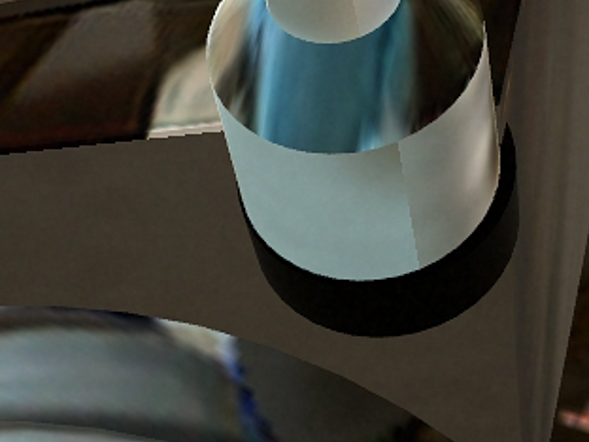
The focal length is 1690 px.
the surface at <495, 157> / the small bottle at <380, 174> distance (cm) ... 3.8
camera range to the surface at <495, 157> (cm) ... 32.4
Euclidean the surface at <331, 123>–the surface at <327, 40> (cm) ... 1.4
distance from camera to the small bottle at <380, 174> (cm) ... 29.4
